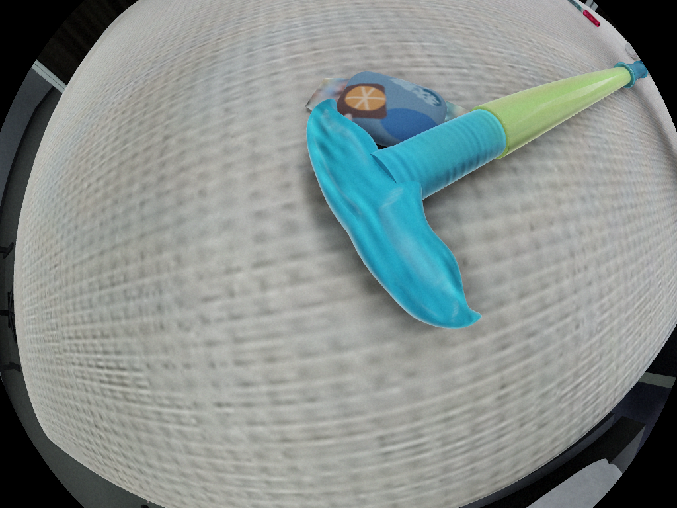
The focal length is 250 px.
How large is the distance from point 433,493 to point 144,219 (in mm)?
170

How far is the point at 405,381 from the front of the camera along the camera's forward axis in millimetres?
72

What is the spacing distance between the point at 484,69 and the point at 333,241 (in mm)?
126

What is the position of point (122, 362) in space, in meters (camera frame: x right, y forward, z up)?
(-0.100, 0.076, -0.050)

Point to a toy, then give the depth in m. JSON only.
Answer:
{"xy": [391, 188], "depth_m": 0.056}

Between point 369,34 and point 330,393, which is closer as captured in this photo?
point 330,393

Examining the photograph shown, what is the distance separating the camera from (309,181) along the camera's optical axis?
0.275ft

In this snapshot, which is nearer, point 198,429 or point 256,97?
point 198,429

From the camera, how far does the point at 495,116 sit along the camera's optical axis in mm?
59

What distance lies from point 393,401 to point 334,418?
0.80 inches

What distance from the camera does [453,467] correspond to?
0.064m

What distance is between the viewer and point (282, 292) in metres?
0.078

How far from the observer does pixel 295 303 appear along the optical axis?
0.254 ft

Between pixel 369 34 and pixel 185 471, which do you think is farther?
pixel 369 34

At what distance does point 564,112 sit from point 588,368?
0.118 meters

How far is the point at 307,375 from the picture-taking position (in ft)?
0.242

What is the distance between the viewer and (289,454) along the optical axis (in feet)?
0.225

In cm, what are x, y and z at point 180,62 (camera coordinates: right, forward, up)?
(-10.3, 10.3, 12.4)
